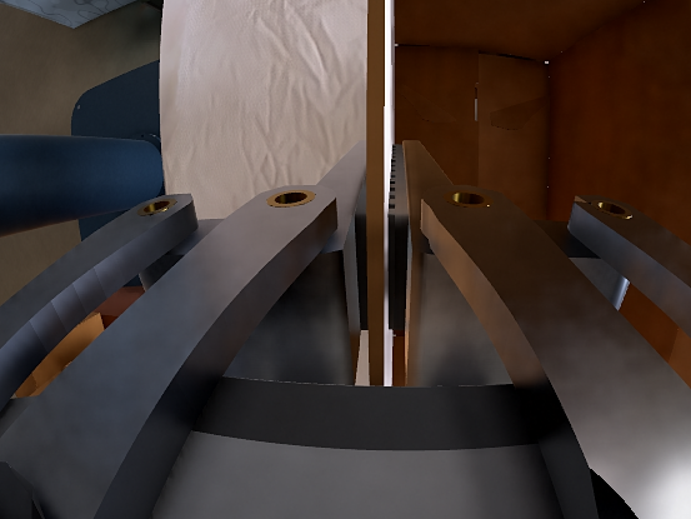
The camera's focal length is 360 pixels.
**Question:** Depth reading at pixel 650,188?
(A) 34.2 centimetres
(B) 18.3 centimetres
(C) 63.9 centimetres
(D) 9.8 centimetres
**Answer:** (D) 9.8 centimetres

**Question:** Find the distance between pixel 100,1 and the camera.
(A) 81.8 centimetres
(B) 153.7 centimetres
(C) 43.5 centimetres
**Answer:** (A) 81.8 centimetres

**Question:** What is the distance between the camera and pixel 479,179?
(A) 14.5 centimetres
(B) 10.3 centimetres
(C) 7.4 centimetres
(D) 20.3 centimetres
**Answer:** (D) 20.3 centimetres

**Question:** Based on this photo, what's the distance between pixel 100,1 and pixel 626,282?
(A) 75.8 centimetres
(B) 287.1 centimetres
(C) 39.0 centimetres
(D) 147.5 centimetres
**Answer:** (D) 147.5 centimetres

**Question:** How far does pixel 626,282 lie from the point of view of this shot?
(A) 1.8 centimetres
(B) 3.7 centimetres
(C) 15.3 centimetres
(D) 7.5 centimetres
**Answer:** (B) 3.7 centimetres

**Question:** Distance from pixel 629,41 to pixel 404,25?
(A) 15.9 centimetres
(B) 11.2 centimetres
**Answer:** (B) 11.2 centimetres

**Question:** Which is farther from the spot the photo was taken from, pixel 404,25 or pixel 629,41?
(A) pixel 629,41
(B) pixel 404,25
**Answer:** (B) pixel 404,25

**Question:** How much is the distance from pixel 537,23 to pixel 650,188?
(A) 19.2 centimetres
(B) 9.6 centimetres
**Answer:** (B) 9.6 centimetres

